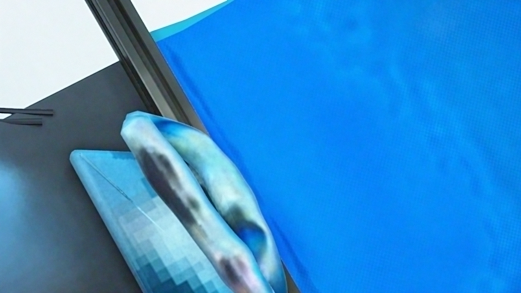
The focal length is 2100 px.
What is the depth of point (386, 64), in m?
1.289
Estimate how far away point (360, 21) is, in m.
1.294
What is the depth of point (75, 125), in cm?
123.4
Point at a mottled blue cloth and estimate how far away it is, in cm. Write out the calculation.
Position in the image: (224, 240)
Opposite edges: (120, 251), (246, 182)
Size in the image = sqrt((246 - 120)**2 + (251 - 182)**2) = 144 px
Physical size ~ 8.5 cm
Depth = focal length * physical size / size in the image = 2100 * 8.5 / 144 = 124.0 cm
